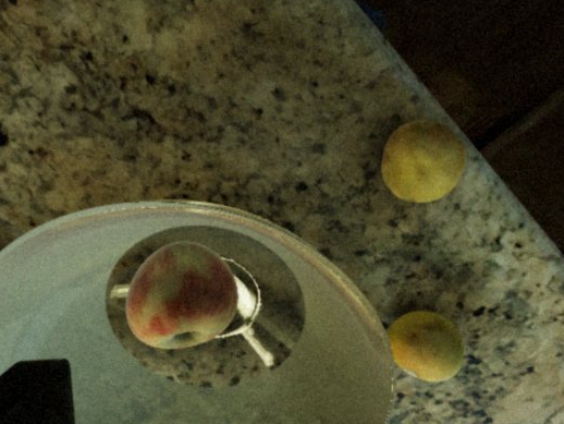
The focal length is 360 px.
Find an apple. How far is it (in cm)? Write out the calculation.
Location: (196, 288)
Opposite edges: (163, 246), (195, 344)
Span in pixels = √((195 - 163)² + (344 - 246)²) = 103 px
Real span ≈ 7.9 cm
Distance from the camera = focal length × real span / span in pixels = 360 × 7.9 / 103 = 27.6 cm
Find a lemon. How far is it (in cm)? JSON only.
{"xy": [416, 348], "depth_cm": 30.2}
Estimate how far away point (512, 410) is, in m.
0.393
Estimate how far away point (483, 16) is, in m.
1.103
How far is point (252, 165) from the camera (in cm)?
29.8
